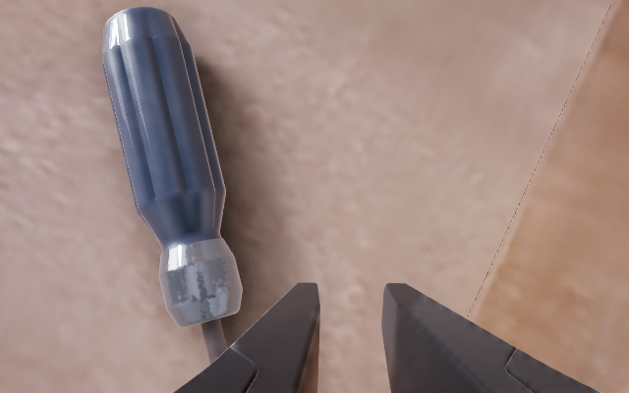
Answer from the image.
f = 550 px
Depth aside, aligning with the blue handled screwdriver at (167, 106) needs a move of five centimetres left and three centimetres up.
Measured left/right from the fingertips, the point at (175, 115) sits five centimetres left.
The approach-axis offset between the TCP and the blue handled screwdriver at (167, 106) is six centimetres.
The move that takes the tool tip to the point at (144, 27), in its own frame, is six centimetres left, five centimetres up and seven centimetres forward.
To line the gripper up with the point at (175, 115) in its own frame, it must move three centimetres up.
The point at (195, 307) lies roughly six centimetres from the fingertips.
